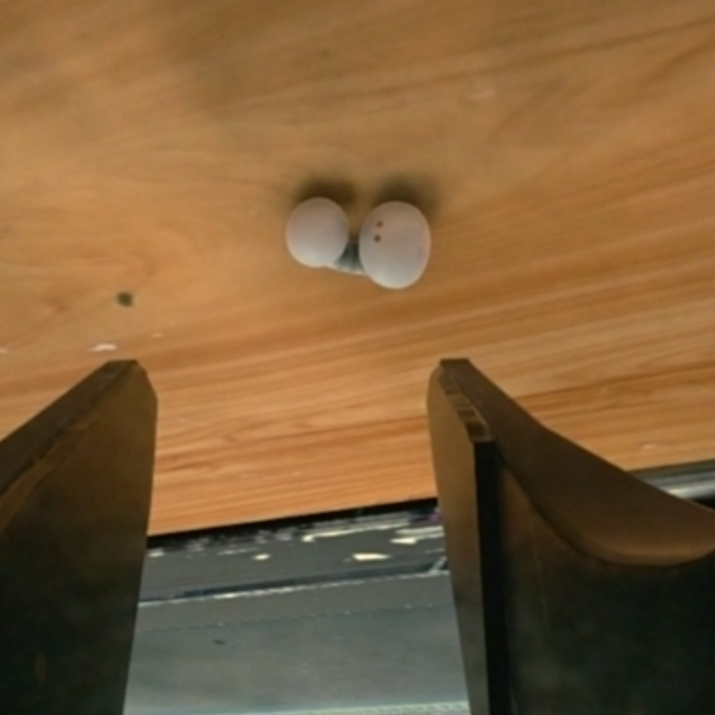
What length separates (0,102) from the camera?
0.157 metres

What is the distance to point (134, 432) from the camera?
0.444 ft

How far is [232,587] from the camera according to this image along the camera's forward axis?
436 millimetres

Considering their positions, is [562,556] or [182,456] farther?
[182,456]

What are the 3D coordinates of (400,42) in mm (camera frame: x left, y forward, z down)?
(-7, 146, -48)

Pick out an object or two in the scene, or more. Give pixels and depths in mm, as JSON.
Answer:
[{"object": "white wireless earbud", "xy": [311, 243], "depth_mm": 174}]

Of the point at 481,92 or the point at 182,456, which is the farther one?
the point at 182,456

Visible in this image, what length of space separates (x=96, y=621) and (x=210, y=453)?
0.183 m

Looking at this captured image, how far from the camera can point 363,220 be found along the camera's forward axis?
0.188 metres

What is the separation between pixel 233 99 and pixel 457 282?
0.071m

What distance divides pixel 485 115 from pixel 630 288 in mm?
68

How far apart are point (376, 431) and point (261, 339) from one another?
64 mm

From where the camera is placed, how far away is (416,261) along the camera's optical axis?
17.5 centimetres

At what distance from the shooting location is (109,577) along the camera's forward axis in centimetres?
12.1

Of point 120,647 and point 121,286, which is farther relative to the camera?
point 121,286

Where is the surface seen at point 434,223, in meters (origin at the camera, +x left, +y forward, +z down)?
(-0.015, 0.189, -0.027)

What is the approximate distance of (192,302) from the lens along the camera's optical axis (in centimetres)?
21.6

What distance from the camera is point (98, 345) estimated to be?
234mm
